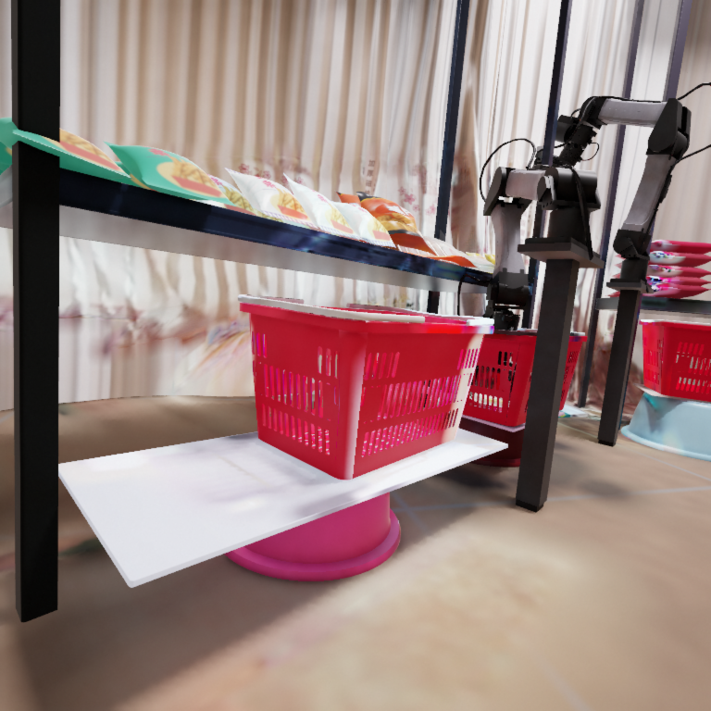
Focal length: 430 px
Operator: Which is the more faraway one, pixel (x=160, y=461) or the white board seen at (x=132, y=503)?
Robot: Pixel (x=160, y=461).
Operator: Depth of pixel (x=240, y=500) from the viewer? A rough figure will do. Don't use digits.
Robot: Forty-five centimetres.
Operator: What is the true 3D distance from the white board seen at (x=132, y=503) to the red basket seen at (x=417, y=339)? A rough figure will do. Don't use digits.
Robot: Thirty-seven centimetres.
